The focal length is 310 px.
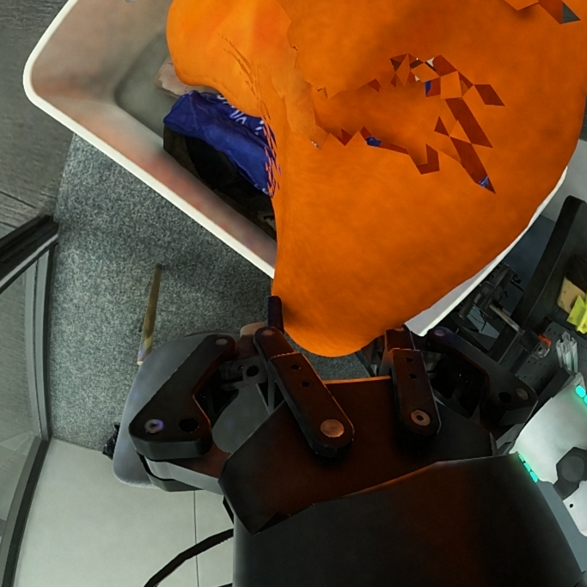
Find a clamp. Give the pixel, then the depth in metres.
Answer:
[491,295], 0.332 metres

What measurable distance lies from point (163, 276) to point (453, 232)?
109.4cm

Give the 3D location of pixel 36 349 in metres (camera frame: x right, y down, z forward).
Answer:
(-1.071, 0.231, 0.963)

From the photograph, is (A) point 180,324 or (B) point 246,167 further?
(A) point 180,324

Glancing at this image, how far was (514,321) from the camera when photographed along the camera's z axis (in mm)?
316

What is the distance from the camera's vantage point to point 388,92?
0.224 ft

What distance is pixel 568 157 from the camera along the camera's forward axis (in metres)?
0.04

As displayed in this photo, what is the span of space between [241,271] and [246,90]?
0.95 metres

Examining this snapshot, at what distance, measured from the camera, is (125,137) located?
0.19m

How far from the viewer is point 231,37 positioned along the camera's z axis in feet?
0.45

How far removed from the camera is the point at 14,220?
0.78 m

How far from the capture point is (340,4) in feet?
0.13

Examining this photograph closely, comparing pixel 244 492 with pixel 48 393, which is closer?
pixel 244 492

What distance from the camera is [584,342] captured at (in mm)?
383

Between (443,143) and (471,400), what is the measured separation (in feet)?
0.33

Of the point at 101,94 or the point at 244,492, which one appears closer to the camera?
the point at 244,492

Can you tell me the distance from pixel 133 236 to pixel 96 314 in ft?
1.24

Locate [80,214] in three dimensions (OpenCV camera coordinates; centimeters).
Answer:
(-71.3, -27.8, 84.8)
